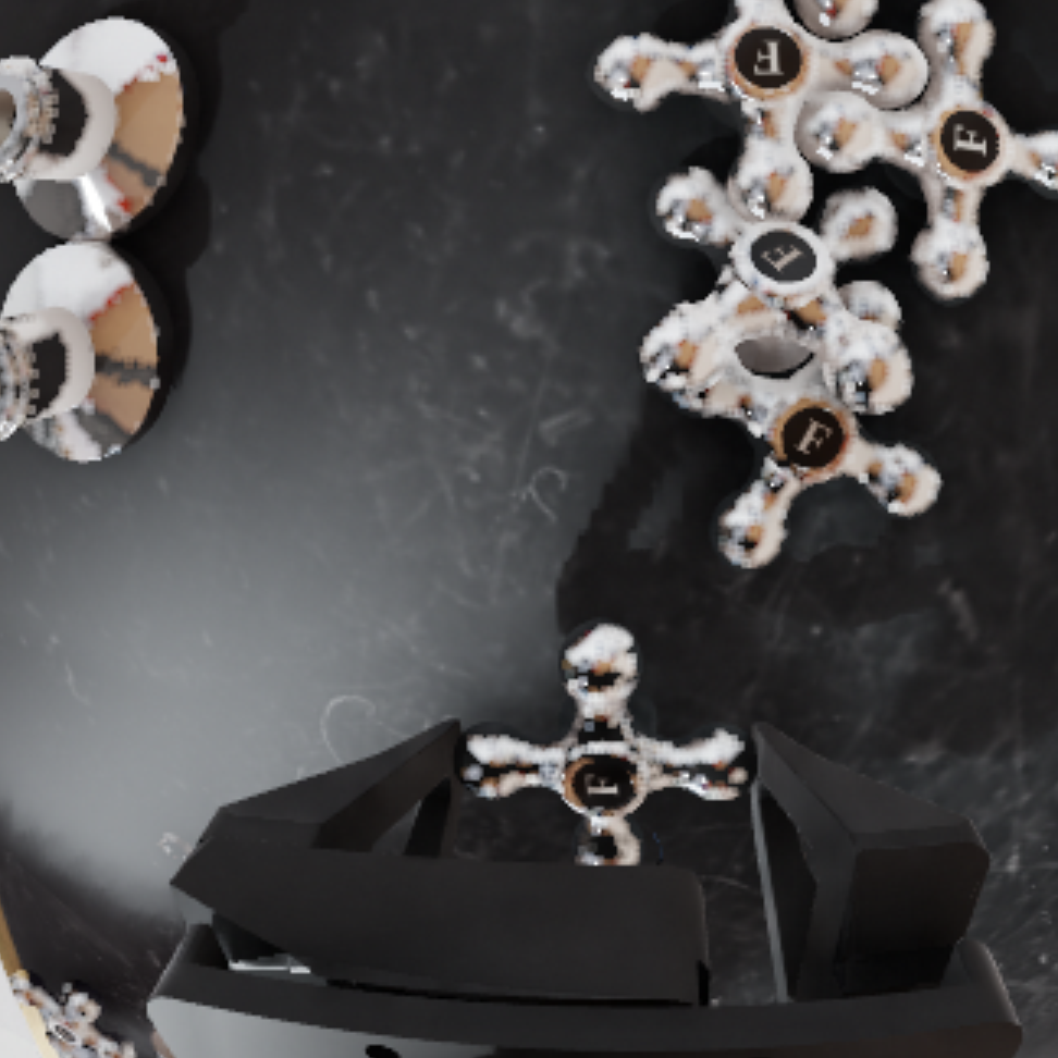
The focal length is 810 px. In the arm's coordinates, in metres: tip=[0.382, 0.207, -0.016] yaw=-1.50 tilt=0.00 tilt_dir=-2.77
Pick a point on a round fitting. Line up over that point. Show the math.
Round fitting: at (89, 311)
Spot straight below the gripper: (610, 679)
Offset right in the image ≈ -0.123 m
Offset up in the image ≈ 0.102 m
Image right, in the arm's axes = (cos(yaw), sin(yaw)) = (cos(-1.50), sin(-1.50)) = (0.071, -0.997)
Image up, in the arm's axes = (-sin(yaw), cos(yaw)) = (0.997, 0.071)
Move = offset right × image right + offset up × image up = -0.123 × (0.071, -0.997) + 0.102 × (0.997, 0.071) = (0.093, 0.130) m
Target = tip + move = (0.382, 0.207) + (0.093, 0.130) = (0.475, 0.337) m
Length of the move = √(0.093² + 0.130²) = 0.160 m
Already lined up (within 0.02 m)? 0.160 ≥ 0.02, so no
